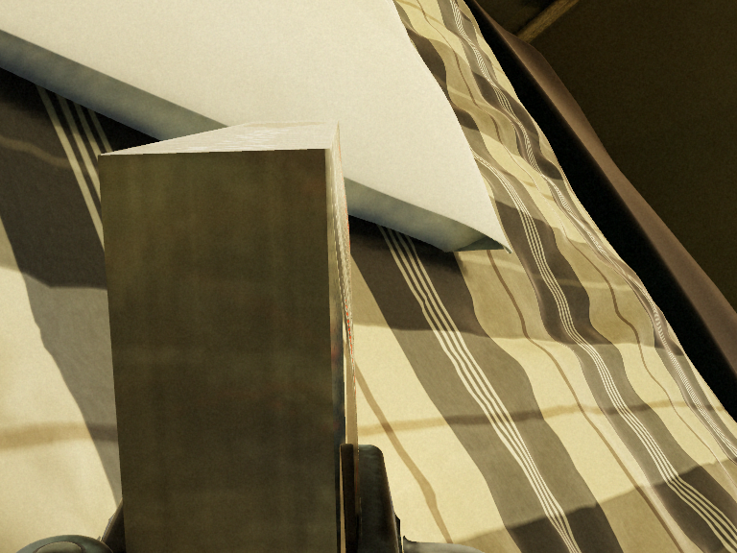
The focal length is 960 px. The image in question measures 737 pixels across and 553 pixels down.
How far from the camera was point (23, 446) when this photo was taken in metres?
0.312

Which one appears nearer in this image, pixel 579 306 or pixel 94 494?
pixel 94 494

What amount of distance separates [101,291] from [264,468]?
0.325m

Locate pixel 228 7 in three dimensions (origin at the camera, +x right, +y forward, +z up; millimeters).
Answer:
(-73, 497, 141)

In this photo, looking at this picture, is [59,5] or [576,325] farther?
[576,325]

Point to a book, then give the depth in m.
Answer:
(244, 304), 0.099 m

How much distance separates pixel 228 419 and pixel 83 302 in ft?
1.017

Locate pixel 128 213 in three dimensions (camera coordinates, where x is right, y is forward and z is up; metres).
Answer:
(-0.025, 0.097, 0.006)

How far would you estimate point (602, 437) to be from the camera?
79.8 cm

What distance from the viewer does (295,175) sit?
96 mm

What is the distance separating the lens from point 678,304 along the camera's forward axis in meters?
1.952

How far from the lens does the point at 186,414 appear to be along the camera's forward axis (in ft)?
0.330

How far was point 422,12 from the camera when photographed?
129.6 centimetres

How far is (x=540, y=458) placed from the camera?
70.5 centimetres

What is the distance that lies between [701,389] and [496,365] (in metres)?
0.641

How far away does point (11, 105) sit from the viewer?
0.443 meters

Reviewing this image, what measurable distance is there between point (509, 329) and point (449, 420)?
0.218 meters

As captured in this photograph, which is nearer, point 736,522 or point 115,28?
point 115,28
